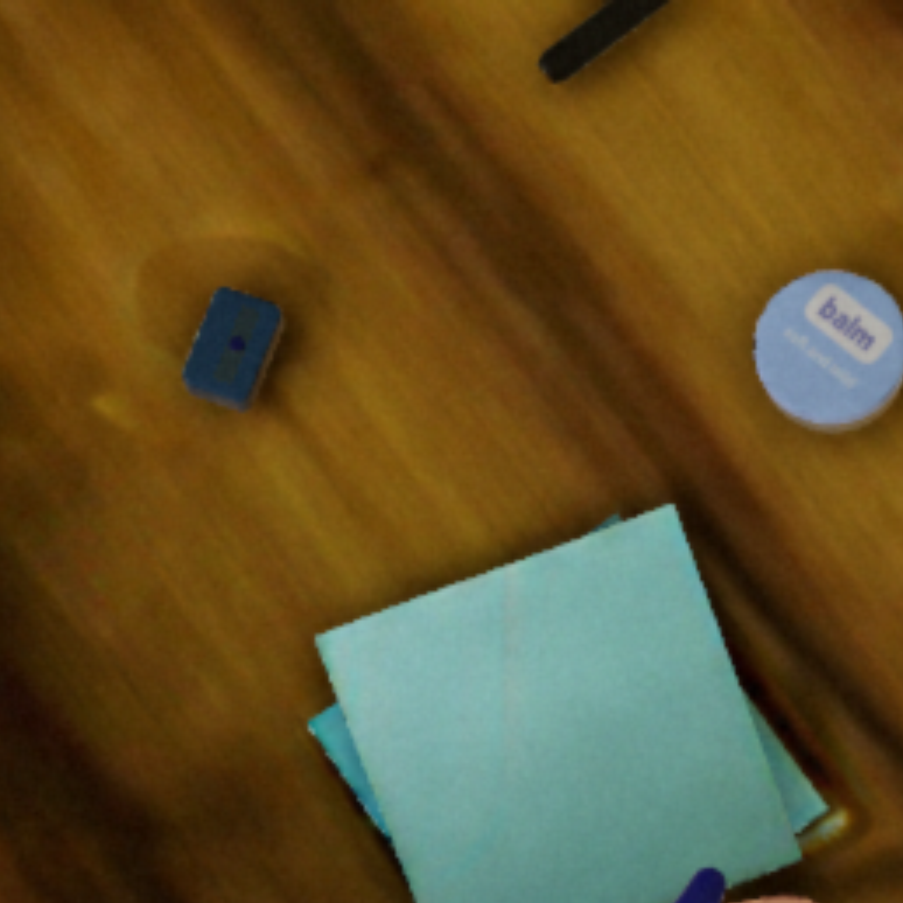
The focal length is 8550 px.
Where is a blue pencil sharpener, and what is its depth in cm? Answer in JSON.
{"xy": [225, 379], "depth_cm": 210.6}
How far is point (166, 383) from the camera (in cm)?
211.8
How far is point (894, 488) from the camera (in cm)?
211.3
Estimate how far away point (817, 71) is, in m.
2.14
